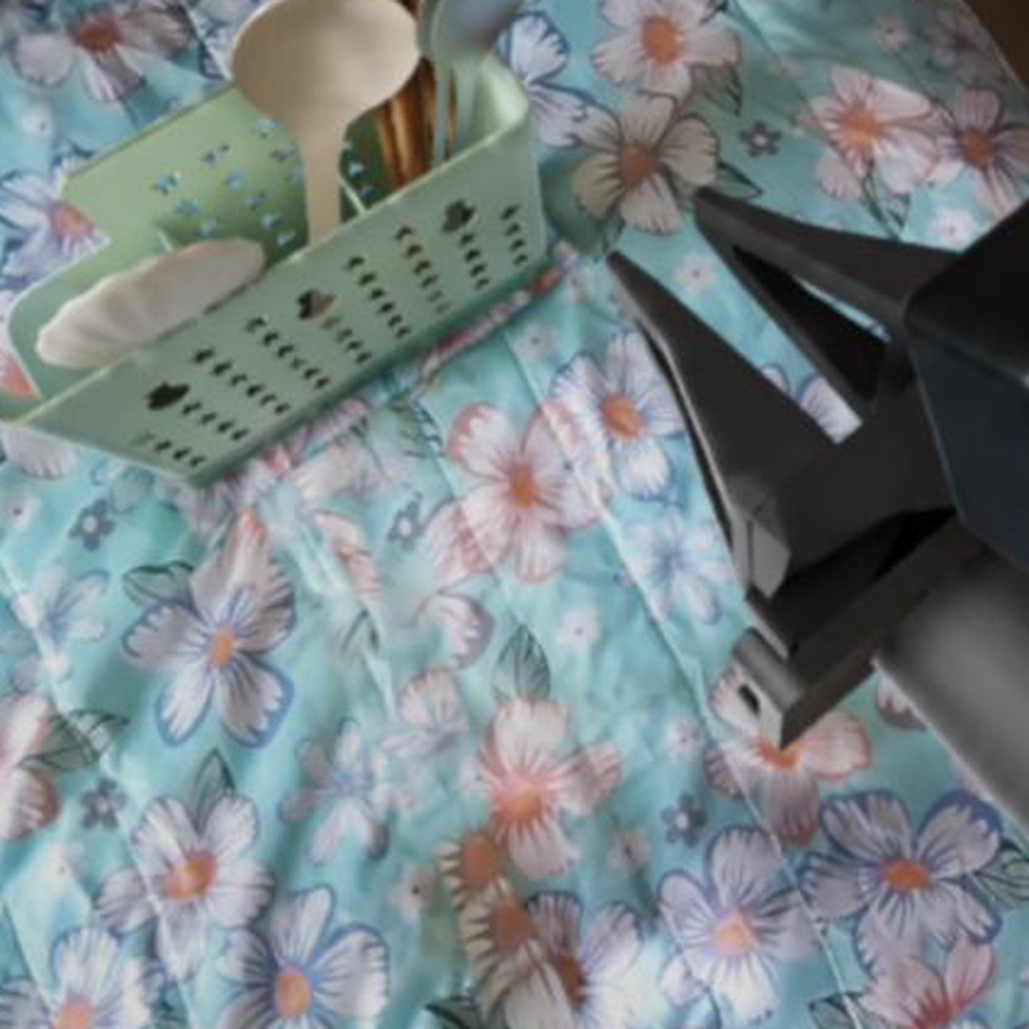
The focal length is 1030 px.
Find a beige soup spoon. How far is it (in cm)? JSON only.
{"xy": [363, 37], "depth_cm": 33.8}
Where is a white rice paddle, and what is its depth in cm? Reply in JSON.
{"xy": [115, 332], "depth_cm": 29.4}
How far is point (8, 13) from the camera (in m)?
0.48
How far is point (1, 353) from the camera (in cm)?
44.5
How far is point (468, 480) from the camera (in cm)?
45.2
